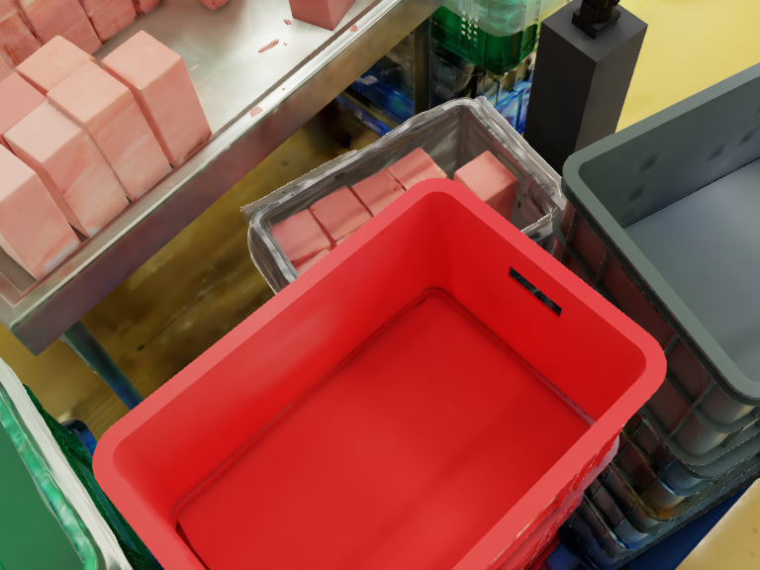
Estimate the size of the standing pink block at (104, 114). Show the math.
True size: about 22.0 cm
Endpoints: (72, 73), (158, 181)
Size in the image = sqrt((158 - 72)^2 + (181 - 73)^2) = 138 px
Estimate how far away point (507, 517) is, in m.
0.803
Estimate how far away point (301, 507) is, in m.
1.062
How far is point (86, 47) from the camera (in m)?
1.518
